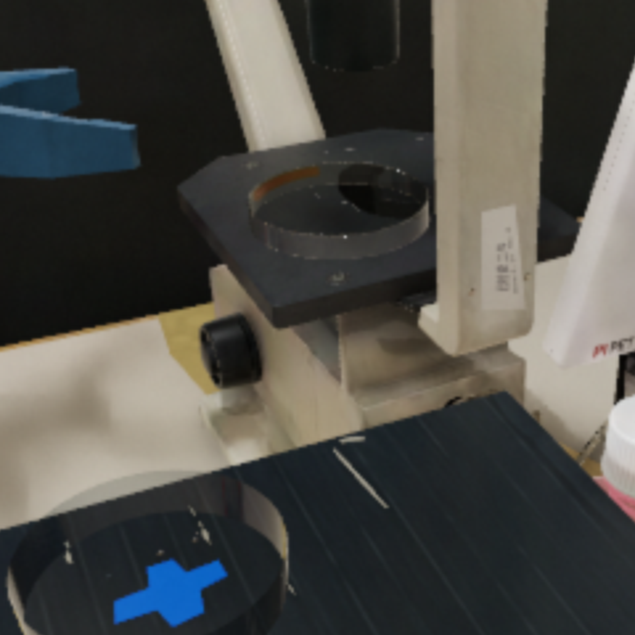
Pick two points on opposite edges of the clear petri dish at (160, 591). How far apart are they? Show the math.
True span ≈ 9.4 cm
Opposite edges: (8, 582), (288, 582)
Span in the image = 288 − 8 = 280 px
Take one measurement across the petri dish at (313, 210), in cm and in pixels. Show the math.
True span ≈ 9.1 cm
Opposite edges: (248, 210), (427, 210)
Span in the image = 427 − 248 = 179 px
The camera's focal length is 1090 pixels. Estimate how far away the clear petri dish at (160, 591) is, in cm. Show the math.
Distance from the camera = focal length × true span / span in the image = 1090 × 9.4 / 280 = 36.6 cm
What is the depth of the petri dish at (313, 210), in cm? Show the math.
Distance from the camera = focal length × true span / span in the image = 1090 × 9.1 / 179 = 55.4 cm
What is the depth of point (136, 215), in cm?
93.2
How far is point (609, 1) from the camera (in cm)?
102.5
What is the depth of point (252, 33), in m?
0.69
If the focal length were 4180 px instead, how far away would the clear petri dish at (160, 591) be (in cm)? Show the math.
Distance from the camera = focal length × true span / span in the image = 4180 × 9.4 / 280 = 140.3 cm
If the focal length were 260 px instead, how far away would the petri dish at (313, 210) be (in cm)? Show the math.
Distance from the camera = focal length × true span / span in the image = 260 × 9.1 / 179 = 13.2 cm
